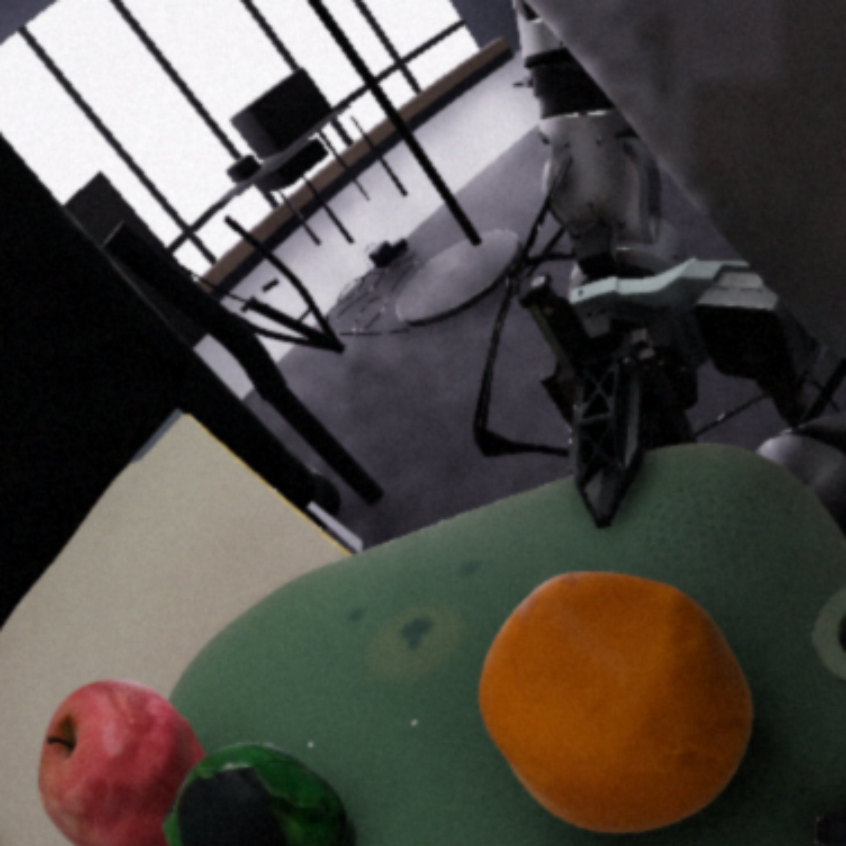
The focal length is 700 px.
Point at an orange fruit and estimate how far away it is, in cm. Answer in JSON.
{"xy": [640, 739], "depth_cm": 13.6}
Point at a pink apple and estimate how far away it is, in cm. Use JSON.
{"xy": [115, 732], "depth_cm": 21.6}
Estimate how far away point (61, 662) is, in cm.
41.5
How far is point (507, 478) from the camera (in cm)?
158.5
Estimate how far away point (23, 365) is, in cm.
59.0
